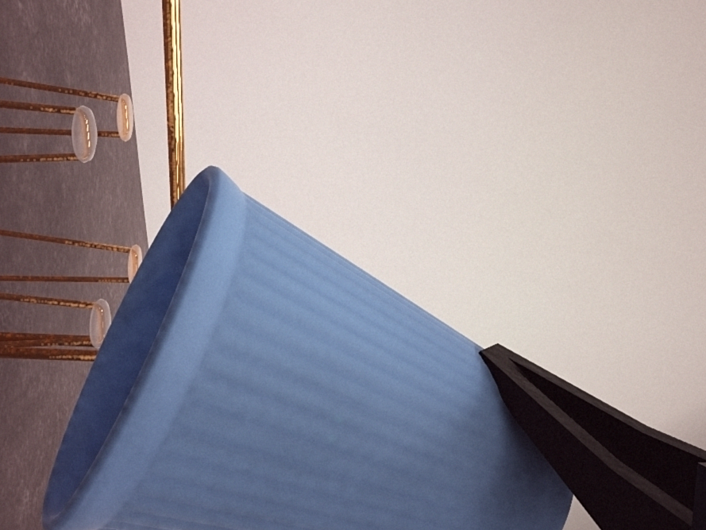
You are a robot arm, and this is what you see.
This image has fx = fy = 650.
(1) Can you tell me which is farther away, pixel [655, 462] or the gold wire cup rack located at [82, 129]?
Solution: gold wire cup rack located at [82, 129]
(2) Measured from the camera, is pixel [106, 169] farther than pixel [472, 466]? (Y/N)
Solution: Y
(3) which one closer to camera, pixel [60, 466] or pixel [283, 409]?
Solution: pixel [283, 409]
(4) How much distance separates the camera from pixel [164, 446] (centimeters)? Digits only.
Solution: 10.4
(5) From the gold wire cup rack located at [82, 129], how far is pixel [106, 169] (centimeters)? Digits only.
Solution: 56.0
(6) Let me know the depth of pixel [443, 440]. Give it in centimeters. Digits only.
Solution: 13.1
